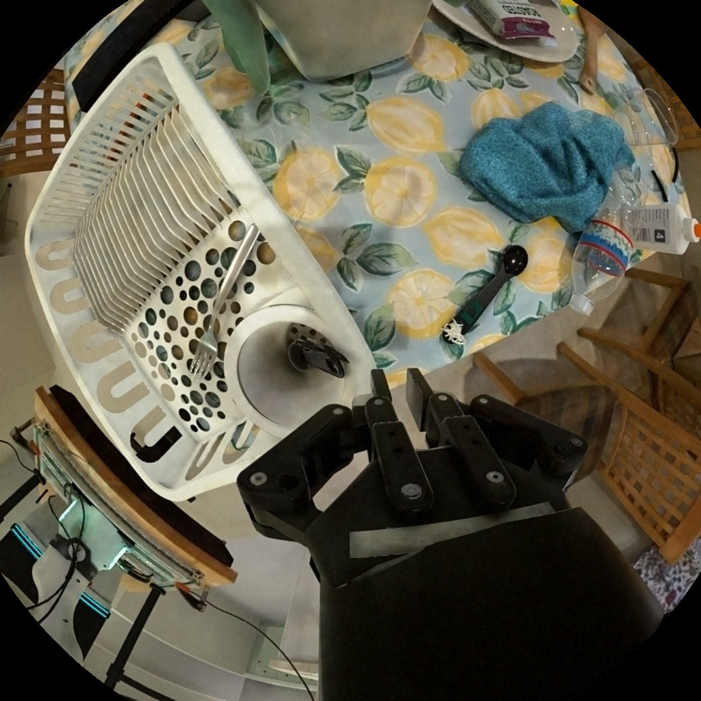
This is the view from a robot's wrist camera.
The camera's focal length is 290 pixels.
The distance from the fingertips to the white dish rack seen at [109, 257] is 39.2 cm.
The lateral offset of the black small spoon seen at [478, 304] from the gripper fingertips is 11.5 cm to the right.
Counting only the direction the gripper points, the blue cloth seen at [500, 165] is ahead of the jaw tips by 9.5 cm.
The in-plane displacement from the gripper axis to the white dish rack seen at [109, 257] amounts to 34.4 cm to the left and 10.2 cm up.
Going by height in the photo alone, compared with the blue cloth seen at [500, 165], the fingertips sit lower.
